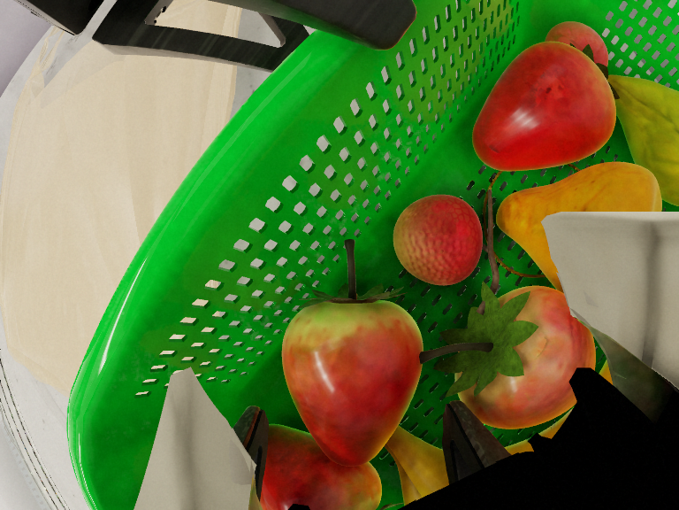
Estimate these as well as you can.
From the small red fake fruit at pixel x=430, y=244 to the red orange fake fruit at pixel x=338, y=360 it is 2 inches.
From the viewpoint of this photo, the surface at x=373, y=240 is 6 inches away.
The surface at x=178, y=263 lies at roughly 3 inches from the camera.
